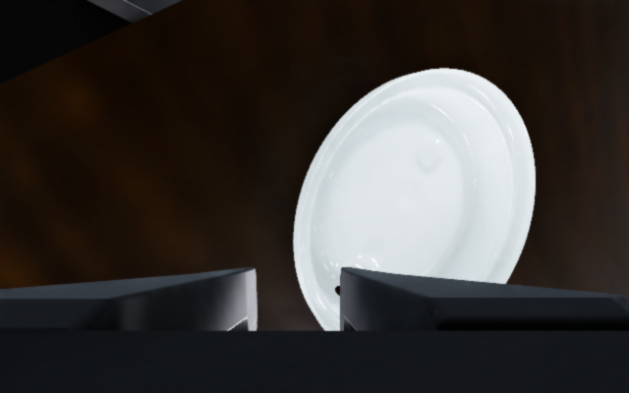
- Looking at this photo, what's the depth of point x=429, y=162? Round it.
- 6 inches.
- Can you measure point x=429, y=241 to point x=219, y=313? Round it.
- 4 inches.
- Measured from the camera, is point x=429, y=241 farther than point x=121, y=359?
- Yep.
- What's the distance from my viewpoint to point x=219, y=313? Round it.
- 3 inches.
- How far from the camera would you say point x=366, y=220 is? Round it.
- 6 inches.
